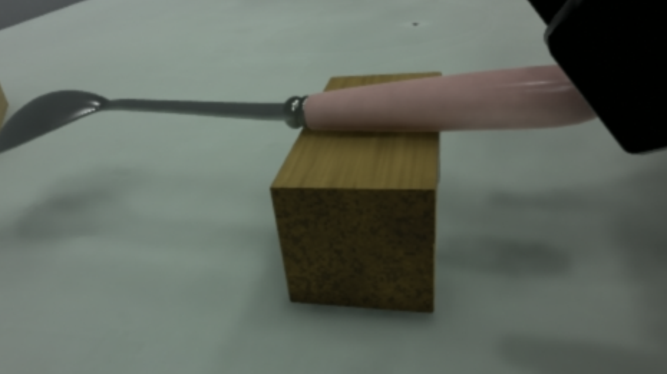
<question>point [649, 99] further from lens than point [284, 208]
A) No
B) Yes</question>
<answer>A</answer>
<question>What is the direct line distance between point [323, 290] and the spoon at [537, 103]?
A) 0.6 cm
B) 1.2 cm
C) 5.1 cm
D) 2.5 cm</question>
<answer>C</answer>
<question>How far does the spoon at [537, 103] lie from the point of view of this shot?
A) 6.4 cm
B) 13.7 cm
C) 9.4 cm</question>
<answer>C</answer>
